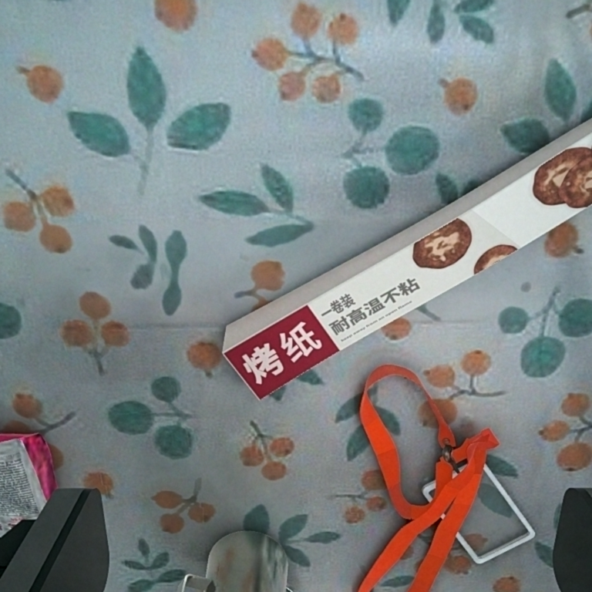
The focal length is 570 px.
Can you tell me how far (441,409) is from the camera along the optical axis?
17.89 inches

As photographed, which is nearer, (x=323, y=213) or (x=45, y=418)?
(x=323, y=213)

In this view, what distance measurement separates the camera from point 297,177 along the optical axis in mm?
395

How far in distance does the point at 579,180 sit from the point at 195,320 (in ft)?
0.911

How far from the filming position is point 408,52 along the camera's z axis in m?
0.368

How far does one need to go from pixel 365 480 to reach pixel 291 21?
0.354 m

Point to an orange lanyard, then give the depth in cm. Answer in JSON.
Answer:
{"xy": [433, 512], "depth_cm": 46.6}

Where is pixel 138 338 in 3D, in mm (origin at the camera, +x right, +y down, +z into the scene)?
(-121, 32, 436)

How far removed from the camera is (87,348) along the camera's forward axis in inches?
17.28

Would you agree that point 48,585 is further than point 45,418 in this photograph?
No

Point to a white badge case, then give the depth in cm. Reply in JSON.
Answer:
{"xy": [482, 533], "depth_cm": 48.8}

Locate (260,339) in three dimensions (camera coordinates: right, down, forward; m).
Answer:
(-0.024, 0.030, 0.387)

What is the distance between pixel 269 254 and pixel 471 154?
0.156 m

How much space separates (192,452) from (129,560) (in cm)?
12.8

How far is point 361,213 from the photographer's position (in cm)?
40.3

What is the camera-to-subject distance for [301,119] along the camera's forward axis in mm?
382

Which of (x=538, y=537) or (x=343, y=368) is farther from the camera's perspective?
(x=538, y=537)

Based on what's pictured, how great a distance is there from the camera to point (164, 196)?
1.312ft

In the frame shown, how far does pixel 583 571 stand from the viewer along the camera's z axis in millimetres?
98
